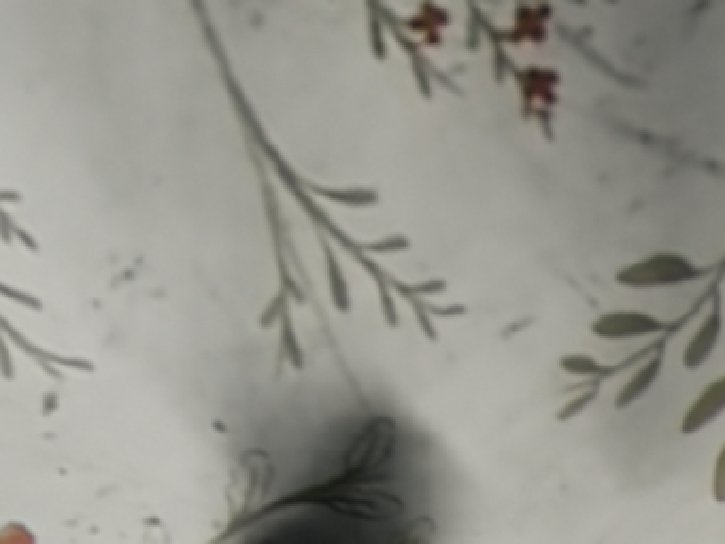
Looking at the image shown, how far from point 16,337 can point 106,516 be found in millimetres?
28

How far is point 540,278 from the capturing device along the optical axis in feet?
0.34

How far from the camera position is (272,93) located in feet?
0.30

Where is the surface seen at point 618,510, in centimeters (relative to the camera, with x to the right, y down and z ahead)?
(3.4, 3.2, 11.9)

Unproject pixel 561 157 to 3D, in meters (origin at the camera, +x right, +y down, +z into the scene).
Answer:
(0.022, -0.012, 0.096)

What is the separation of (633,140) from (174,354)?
2.28 inches

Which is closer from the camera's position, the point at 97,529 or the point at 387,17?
the point at 387,17

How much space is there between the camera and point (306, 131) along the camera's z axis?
0.09m

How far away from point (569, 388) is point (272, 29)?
0.06 m

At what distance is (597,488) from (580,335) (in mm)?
24

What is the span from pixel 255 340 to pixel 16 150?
0.112ft

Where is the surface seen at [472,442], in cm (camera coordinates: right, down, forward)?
(1.4, 2.2, 11.3)

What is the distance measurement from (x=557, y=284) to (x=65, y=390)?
6.1cm

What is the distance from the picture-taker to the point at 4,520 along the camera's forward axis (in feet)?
0.38

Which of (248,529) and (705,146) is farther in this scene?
(248,529)

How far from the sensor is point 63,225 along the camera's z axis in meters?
0.10

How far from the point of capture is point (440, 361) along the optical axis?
0.11 metres

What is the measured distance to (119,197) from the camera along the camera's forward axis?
0.318 ft

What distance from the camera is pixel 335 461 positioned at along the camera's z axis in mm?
114

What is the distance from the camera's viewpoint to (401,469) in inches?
4.52

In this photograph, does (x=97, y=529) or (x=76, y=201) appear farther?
(x=97, y=529)
